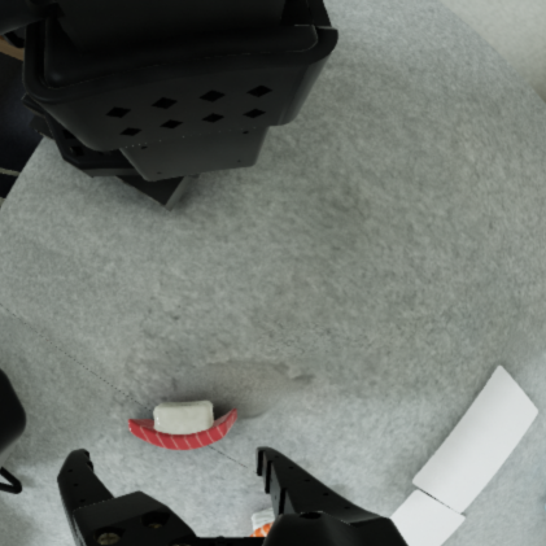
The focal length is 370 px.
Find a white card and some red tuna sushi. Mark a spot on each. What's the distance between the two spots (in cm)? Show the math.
White card: pixel (483, 426), depth ≈ 17.7 cm
Red tuna sushi: pixel (165, 429), depth ≈ 15.8 cm
Difference across the image ≈ 18.4 cm
Depth difference = 17.7 - 15.8 = 1.9 cm
Total distance = √(difference across the image² + depth difference²) = √(18.4² + 1.9²) = 18.5 cm
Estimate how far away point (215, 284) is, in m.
0.169
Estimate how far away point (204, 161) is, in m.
0.105
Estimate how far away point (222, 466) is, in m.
0.181
